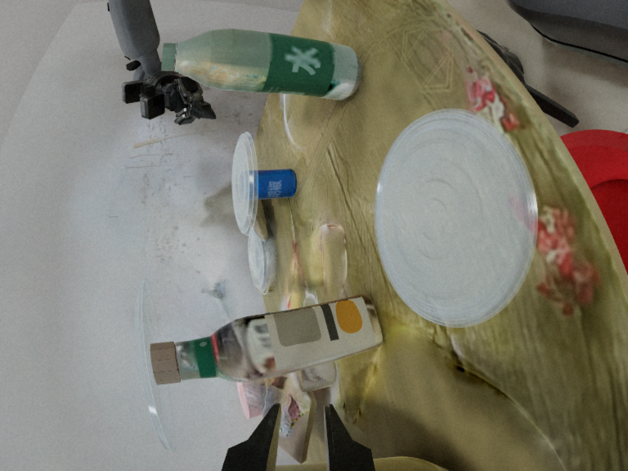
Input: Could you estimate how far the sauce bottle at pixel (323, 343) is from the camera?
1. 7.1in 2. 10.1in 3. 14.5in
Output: 2. 10.1in
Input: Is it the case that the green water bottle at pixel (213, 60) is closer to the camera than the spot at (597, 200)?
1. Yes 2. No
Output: 1. Yes
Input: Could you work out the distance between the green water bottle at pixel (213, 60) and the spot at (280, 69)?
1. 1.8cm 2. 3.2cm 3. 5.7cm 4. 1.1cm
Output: 3. 5.7cm
